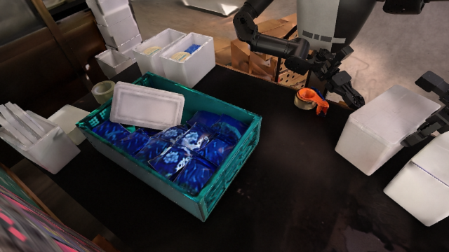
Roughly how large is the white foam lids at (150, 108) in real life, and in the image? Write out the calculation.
Physical span: about 28.3 cm
Endpoints: (112, 102), (182, 114)
Span in pixels = sqrt((182 - 112)^2 + (114 - 102)^2) = 71 px
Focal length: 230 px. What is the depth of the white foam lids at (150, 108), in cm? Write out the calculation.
Depth = focal length * physical span / span in pixels = 230 * 28.3 / 71 = 91.7 cm
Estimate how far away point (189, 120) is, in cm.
103.4
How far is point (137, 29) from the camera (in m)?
2.035
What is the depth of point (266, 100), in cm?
118.1
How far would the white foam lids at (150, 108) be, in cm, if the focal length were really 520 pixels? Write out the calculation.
Depth = focal length * physical span / span in pixels = 520 * 28.3 / 71 = 207.3 cm
